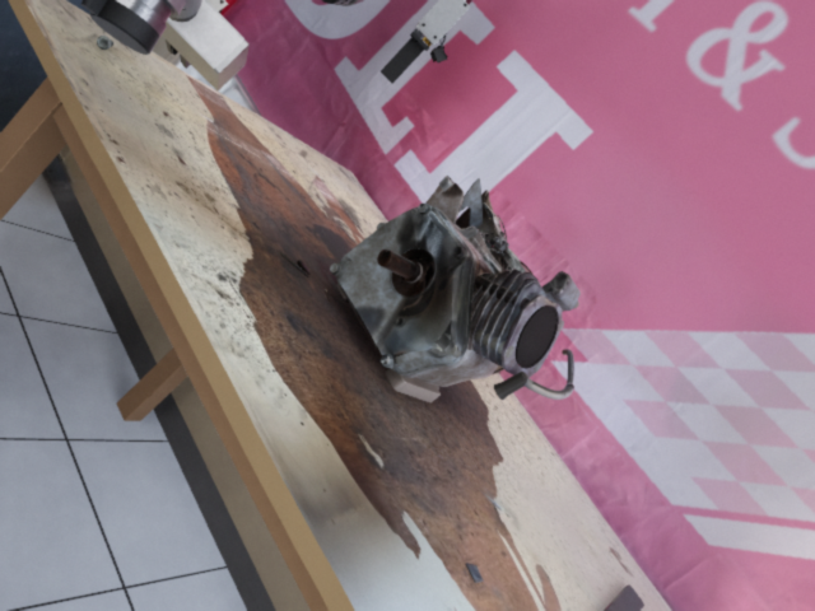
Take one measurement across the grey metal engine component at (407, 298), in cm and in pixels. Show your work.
True size ≈ 14.7 cm
Edge pixels: (361, 325), (475, 260)
Size in pixels = sqrt((475 - 361)^2 + (325 - 260)^2) = 131 px
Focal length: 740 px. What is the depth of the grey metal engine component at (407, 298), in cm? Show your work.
Depth = focal length * true size / size in pixels = 740 * 14.7 / 131 = 83.0 cm
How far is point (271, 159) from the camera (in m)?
1.086
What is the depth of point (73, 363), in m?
1.499
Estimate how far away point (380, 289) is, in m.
0.844
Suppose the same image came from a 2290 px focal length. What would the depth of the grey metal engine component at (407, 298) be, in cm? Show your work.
Depth = focal length * true size / size in pixels = 2290 * 14.7 / 131 = 257.0 cm
